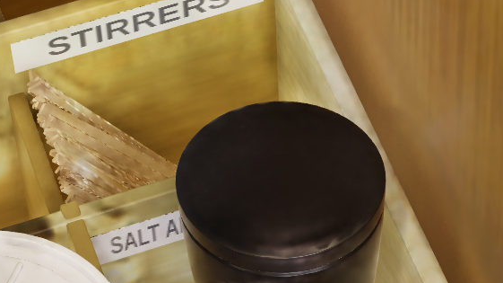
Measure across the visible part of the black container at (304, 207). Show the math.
True span ~ 5.6 cm
Edges: (178, 207), (383, 207)
Span in pixels = 383 - 178 = 205 px
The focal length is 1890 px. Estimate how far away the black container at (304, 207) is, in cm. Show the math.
Distance = focal length * true span / span in pixels = 1890 * 5.6 / 205 = 51.6 cm
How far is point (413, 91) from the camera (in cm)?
56.2
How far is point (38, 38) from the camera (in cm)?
61.2
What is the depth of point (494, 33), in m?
0.483
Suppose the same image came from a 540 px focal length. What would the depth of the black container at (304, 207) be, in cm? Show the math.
Distance = focal length * true span / span in pixels = 540 * 5.6 / 205 = 14.8 cm
